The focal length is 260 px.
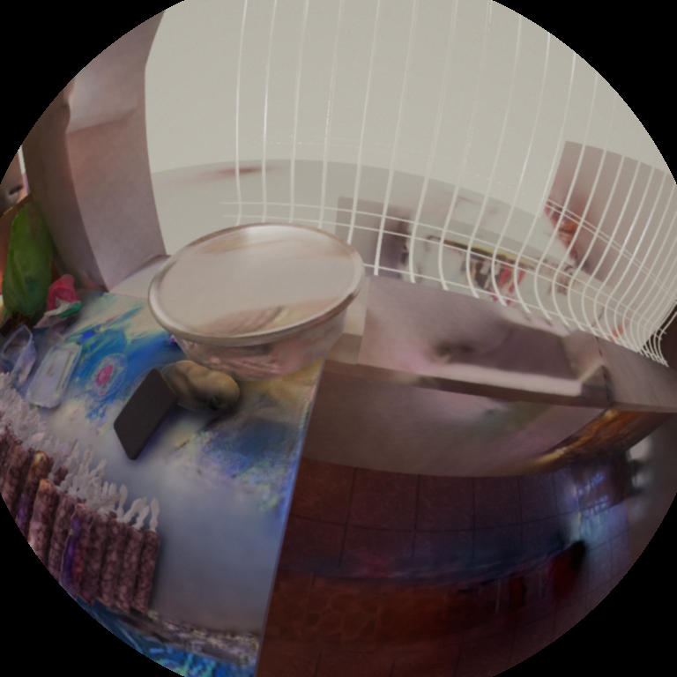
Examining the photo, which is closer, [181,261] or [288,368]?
[288,368]

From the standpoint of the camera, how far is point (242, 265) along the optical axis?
32.6cm

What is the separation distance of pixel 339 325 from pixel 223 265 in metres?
0.188

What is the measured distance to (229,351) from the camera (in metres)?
0.286

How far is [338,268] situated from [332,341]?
0.345 feet

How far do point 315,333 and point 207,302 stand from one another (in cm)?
14.0

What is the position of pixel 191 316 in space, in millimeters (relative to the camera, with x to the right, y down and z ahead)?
(-171, -25, 264)

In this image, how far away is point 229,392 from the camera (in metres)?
0.298

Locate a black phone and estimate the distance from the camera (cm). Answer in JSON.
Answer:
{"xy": [153, 404], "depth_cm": 25.6}

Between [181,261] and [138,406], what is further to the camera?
[181,261]

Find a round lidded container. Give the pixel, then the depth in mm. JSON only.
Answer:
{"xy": [304, 264], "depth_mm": 341}

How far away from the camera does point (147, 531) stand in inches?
6.40

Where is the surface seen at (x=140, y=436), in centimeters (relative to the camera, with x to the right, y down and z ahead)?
(-24.5, 12.2, 23.5)

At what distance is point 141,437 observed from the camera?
23.4cm

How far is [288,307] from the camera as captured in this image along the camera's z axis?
28.5cm

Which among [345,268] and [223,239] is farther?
[223,239]

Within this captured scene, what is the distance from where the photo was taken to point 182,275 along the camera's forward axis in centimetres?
31.3

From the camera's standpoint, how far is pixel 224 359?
29.0cm

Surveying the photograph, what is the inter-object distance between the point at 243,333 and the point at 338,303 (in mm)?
113
